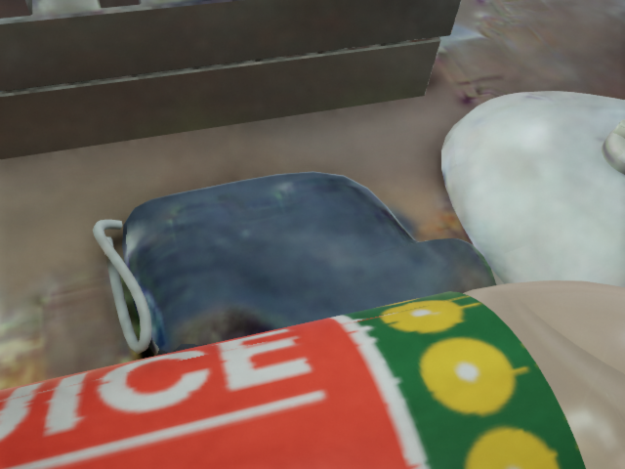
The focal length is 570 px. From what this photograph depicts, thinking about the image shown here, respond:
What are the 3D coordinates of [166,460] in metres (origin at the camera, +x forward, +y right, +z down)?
(0.105, -0.027, 0.041)

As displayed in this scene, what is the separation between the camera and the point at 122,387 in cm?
12.1

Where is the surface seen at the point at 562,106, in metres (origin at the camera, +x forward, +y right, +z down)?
(0.261, 0.114, -0.059)

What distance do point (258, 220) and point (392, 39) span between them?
0.11 meters

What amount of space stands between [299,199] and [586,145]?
4.82 inches

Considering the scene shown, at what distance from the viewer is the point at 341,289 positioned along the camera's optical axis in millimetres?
209

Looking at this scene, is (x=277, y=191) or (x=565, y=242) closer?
(x=565, y=242)

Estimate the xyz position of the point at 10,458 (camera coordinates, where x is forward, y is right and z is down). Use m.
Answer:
(0.105, -0.055, 0.041)

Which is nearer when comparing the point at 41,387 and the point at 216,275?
the point at 41,387

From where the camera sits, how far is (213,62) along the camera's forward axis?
252mm

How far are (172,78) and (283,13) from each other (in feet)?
0.18

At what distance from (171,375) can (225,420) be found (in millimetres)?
19

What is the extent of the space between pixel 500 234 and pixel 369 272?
0.187ft

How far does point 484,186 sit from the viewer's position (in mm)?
239

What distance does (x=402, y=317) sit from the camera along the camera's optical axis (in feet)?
0.45

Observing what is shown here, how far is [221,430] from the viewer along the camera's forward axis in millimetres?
110

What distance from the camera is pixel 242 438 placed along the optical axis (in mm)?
109

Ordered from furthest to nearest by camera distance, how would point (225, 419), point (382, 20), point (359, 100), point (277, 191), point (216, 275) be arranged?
point (359, 100) > point (382, 20) > point (277, 191) > point (216, 275) > point (225, 419)

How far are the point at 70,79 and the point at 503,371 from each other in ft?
0.67

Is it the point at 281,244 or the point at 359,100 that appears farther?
the point at 359,100

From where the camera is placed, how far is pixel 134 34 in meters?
0.23

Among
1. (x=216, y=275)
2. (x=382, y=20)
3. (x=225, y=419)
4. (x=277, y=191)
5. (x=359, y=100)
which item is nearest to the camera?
(x=225, y=419)

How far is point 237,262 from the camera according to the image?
21.4cm
